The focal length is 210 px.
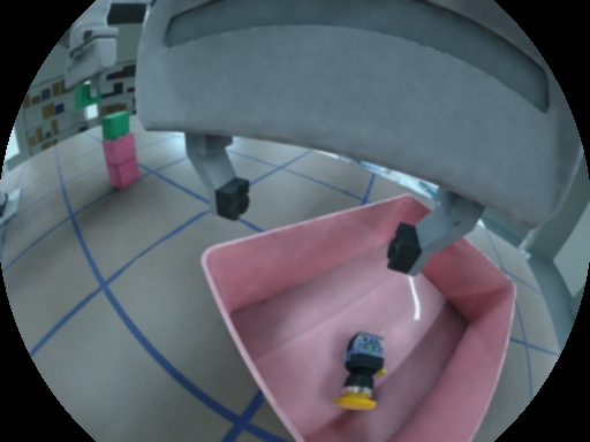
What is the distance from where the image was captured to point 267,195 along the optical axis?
0.418 meters

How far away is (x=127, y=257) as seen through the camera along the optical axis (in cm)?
22.7

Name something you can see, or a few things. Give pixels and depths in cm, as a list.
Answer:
- pink cube (120, 172): 32.5 cm
- button (357, 388): 12.9 cm

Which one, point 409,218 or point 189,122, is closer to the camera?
point 189,122

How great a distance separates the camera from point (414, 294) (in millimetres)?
260

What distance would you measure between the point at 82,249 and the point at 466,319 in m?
0.645

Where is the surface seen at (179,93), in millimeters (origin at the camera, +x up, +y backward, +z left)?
(50, -61, 46)

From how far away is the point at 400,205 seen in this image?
0.990ft

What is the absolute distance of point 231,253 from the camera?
0.161 m

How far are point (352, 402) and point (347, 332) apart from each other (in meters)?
0.091

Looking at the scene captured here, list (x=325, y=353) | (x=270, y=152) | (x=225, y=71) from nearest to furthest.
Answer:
(x=225, y=71), (x=325, y=353), (x=270, y=152)

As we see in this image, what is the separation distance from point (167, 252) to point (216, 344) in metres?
0.153

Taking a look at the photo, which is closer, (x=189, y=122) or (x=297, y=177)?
(x=189, y=122)

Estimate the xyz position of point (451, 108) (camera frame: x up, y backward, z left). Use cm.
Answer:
(3.0, -3.7, -4.1)

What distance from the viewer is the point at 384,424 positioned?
118 millimetres

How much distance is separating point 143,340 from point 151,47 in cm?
25.0

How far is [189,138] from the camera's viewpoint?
0.080m

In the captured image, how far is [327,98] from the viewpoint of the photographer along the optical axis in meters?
0.049
